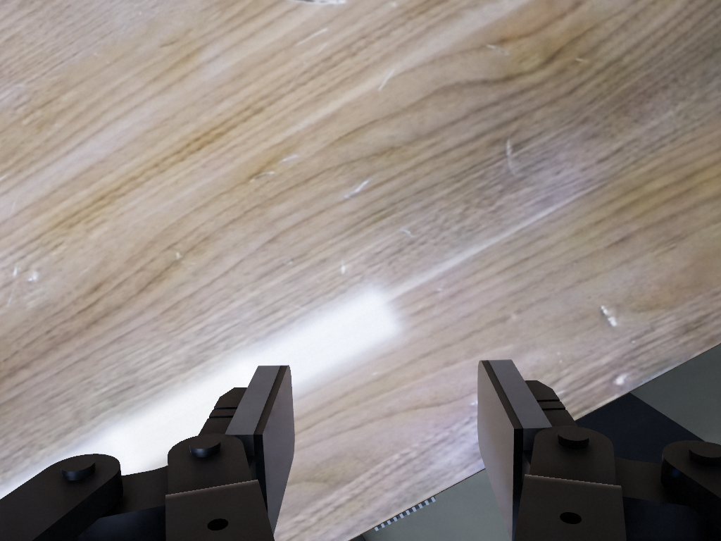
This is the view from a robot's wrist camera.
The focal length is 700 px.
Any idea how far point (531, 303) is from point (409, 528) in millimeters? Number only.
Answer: 1001
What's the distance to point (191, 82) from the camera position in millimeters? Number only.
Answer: 389
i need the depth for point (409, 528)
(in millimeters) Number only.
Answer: 1281
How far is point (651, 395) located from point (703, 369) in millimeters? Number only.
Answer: 102
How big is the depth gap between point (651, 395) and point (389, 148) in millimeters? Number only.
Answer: 866
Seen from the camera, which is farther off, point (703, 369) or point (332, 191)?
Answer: point (703, 369)
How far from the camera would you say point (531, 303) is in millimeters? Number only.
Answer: 388
